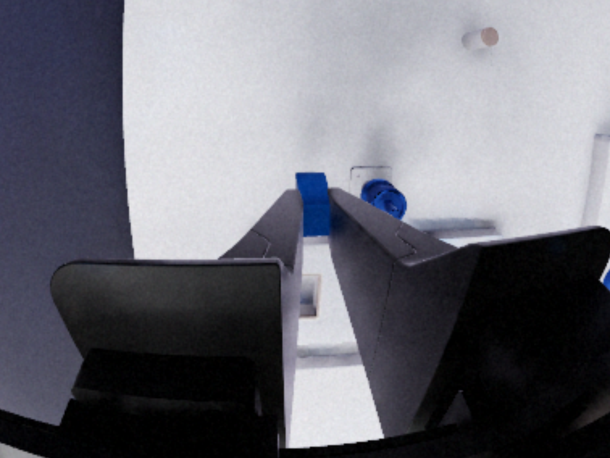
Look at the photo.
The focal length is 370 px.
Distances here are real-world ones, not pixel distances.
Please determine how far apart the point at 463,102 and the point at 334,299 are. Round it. approx. 0.10 metres
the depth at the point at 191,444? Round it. approx. 0.04 metres
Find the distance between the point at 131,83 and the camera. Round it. approx. 0.12 metres
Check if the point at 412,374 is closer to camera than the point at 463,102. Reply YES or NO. YES
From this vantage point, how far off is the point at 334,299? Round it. approx. 0.15 metres
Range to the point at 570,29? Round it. approx. 0.13 metres
